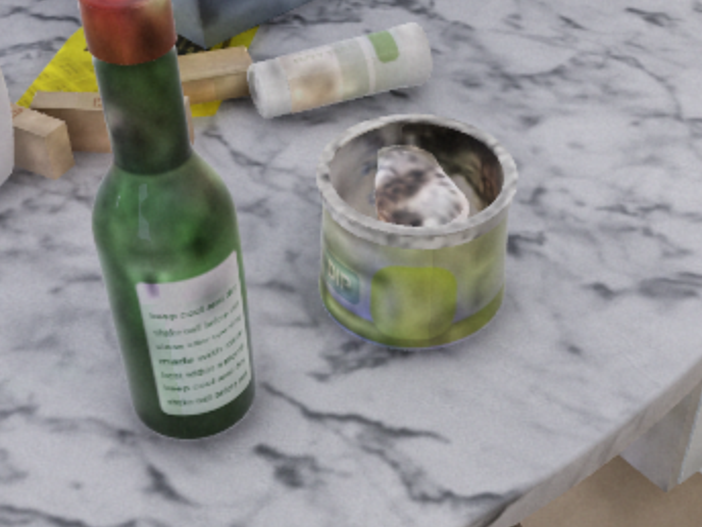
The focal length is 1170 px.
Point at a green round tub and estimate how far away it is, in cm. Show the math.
Location: (407, 197)
Endpoints: (417, 114), (417, 351)
Span in pixels = 351 - 114 = 237 px
Physical span ≈ 10.1 cm
Distance = focal length · physical span / span in pixels = 1170 · 10.1 / 237 = 49.9 cm
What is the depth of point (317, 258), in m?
0.525
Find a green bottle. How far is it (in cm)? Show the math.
Location: (201, 380)
Endpoints: (96, 254), (240, 236)
Span in pixels = √((240 - 96)² + (254 - 236)²) = 145 px
Physical span ≈ 4.8 cm
Distance = focal length · physical span / span in pixels = 1170 · 4.8 / 145 = 38.7 cm
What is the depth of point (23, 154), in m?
0.559
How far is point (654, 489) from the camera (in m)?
1.384
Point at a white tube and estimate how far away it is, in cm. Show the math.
Location: (333, 72)
Endpoints: (290, 85), (430, 50)
Span in pixels = √((430 - 290)² + (85 - 50)²) = 144 px
Physical span ≈ 7.6 cm
Distance = focal length · physical span / span in pixels = 1170 · 7.6 / 144 = 61.8 cm
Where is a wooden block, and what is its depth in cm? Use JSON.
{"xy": [35, 148], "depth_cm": 55.1}
